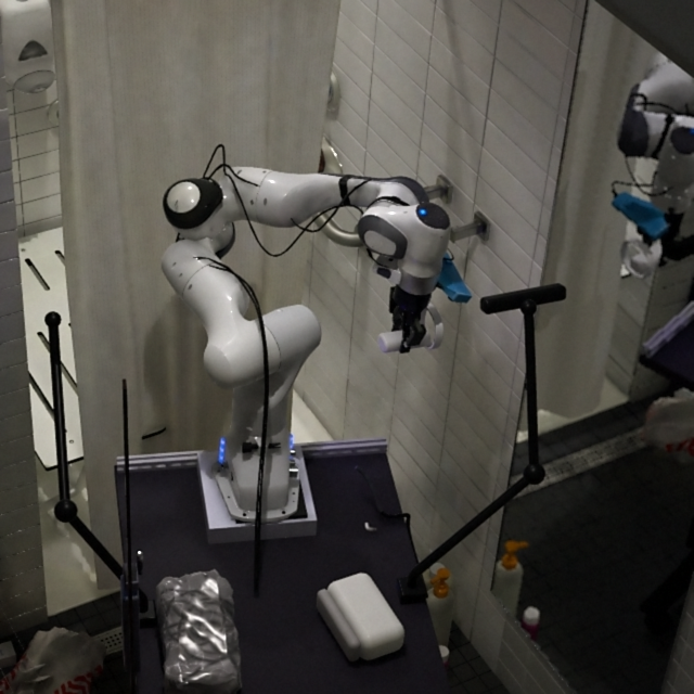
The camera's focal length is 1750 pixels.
Question: Give the depth of the white rounded box at <359, 599> relative to the camera.
Answer: 3.36 m.

Question: what depth is the spot at pixel <547, 39> at
Answer: 3.42 m.

Question: Estimate depth: the spot at pixel <691, 615>.
Answer: 3.56 m.

Question: What is the distance between the camera and the spot at pixel <182, 351>?
Answer: 4.15 m.

